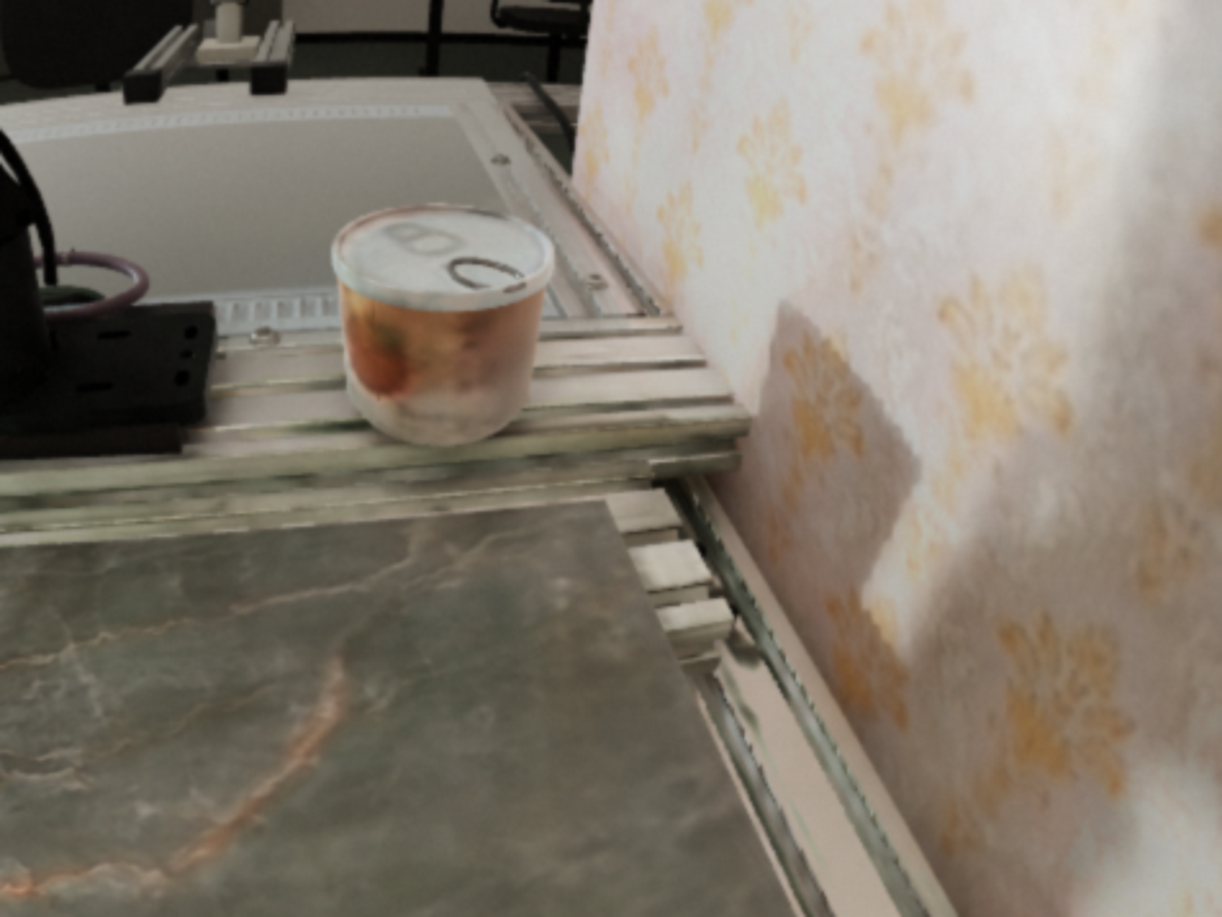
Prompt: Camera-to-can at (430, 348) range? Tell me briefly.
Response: About 27.4 cm.

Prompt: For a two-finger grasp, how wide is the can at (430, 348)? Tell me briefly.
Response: My estimate is 7.0 cm.

